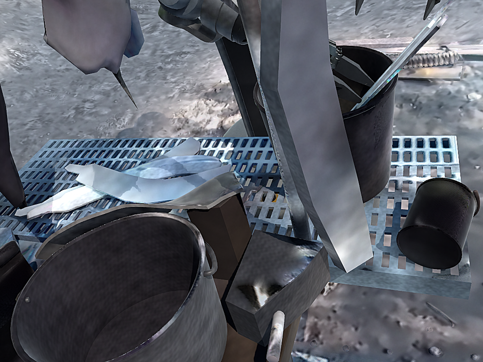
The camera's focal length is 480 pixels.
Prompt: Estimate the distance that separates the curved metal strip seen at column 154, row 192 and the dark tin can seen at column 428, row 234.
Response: Approximately 46.7 cm.

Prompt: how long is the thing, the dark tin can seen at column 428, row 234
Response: Approximately 11.6 cm.

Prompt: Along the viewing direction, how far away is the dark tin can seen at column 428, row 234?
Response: Looks like 56.3 cm.

